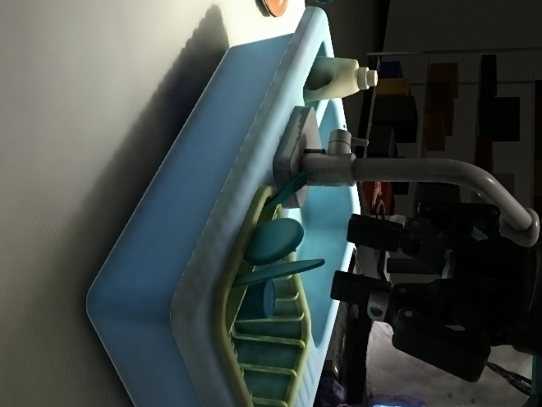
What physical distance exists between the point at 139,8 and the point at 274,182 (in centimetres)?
16.6

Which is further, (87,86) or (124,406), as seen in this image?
(124,406)

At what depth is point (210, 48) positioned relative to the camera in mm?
730

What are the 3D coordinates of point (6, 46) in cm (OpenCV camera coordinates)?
(-14.9, -8.9, 45.4)

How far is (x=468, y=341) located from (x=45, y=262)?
26.1 cm

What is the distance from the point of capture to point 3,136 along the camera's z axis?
453 mm

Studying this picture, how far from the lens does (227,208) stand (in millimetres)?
524

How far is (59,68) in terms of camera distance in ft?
1.65

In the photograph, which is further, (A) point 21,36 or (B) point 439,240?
(B) point 439,240

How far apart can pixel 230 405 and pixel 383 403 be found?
706mm

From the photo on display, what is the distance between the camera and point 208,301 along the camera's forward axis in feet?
1.58

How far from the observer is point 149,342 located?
0.52m

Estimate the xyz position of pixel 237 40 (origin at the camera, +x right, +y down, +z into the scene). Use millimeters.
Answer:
(-33, -164, 795)

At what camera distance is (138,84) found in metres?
0.60

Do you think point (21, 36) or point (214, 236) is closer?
point (21, 36)

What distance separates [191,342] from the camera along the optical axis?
47.1cm

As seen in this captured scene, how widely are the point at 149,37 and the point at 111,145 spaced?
104mm
